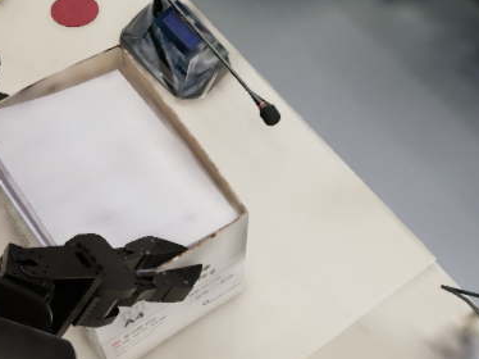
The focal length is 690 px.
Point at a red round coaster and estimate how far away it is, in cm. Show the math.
Pixel: (67, 5)
Edge pixels: (49, 10), (98, 10)
Size in pixels = 98 - 49 = 49 px
Actual size ~ 9.1 cm
Distance = focal length * actual size / size in pixels = 690 * 9.1 / 49 = 128.1 cm
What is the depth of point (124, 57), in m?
0.968
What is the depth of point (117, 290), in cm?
66.6
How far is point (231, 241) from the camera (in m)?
0.868
